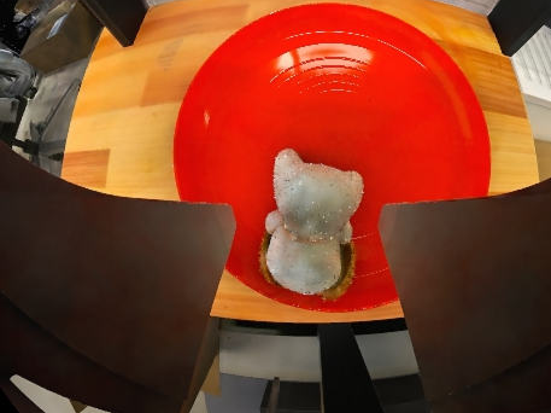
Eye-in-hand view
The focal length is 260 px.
<question>how far r the fingers from point (345,371)
No need to be exact.</question>
<answer>39 cm</answer>
<question>How far does the TCP still need to travel forward to reach the level of point (533,3)? No need to be exact.</question>
<answer>10 cm</answer>
<question>How far does point (484,109) sit from the gripper fingertips? No need to be exact.</question>
<answer>16 cm</answer>
<question>Does reaching point (533,3) mean moving the hand left or right?</question>
<answer>right</answer>
